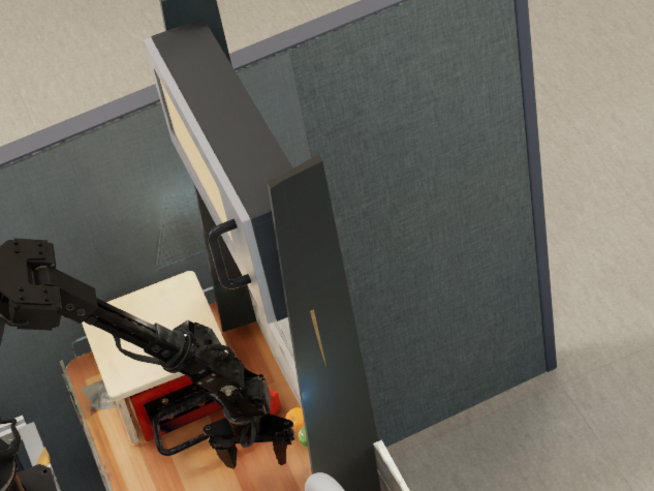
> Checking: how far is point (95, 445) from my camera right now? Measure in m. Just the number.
2.11
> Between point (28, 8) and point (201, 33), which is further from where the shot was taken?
point (28, 8)
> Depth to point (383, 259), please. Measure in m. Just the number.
2.44
